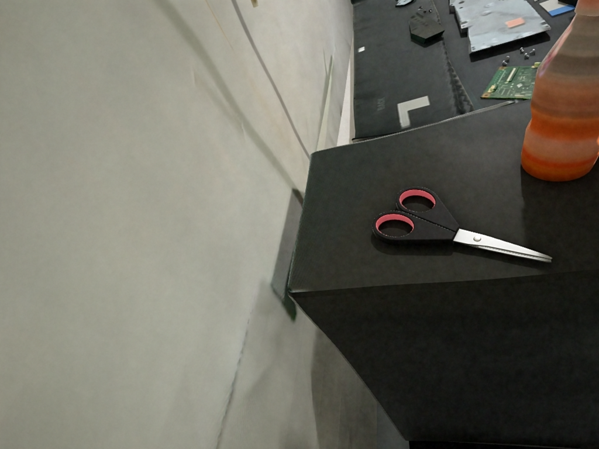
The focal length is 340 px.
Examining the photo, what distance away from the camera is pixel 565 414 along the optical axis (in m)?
0.381

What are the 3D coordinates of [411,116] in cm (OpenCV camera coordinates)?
(16.6, -16.0, 50.6)

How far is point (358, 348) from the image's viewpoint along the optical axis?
0.336 metres

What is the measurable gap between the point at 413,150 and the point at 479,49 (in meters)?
0.347

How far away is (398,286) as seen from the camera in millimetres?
249

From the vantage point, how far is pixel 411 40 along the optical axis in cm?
66.2

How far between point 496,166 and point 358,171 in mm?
121

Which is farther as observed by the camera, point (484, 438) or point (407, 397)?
point (484, 438)

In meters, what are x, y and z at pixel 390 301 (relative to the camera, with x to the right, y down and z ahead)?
(0.070, 0.059, 0.263)

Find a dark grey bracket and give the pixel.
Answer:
[426,31]

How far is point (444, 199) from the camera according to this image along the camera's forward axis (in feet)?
0.927

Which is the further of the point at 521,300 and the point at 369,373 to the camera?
the point at 369,373

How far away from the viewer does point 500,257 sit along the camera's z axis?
0.233m

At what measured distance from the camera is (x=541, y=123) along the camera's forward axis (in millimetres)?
236

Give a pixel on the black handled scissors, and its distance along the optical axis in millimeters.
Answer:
[437, 230], 256 millimeters

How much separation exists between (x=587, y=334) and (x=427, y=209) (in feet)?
0.490

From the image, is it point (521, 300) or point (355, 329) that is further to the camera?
point (355, 329)

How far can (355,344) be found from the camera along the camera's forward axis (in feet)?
1.081

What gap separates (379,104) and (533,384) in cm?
42.8
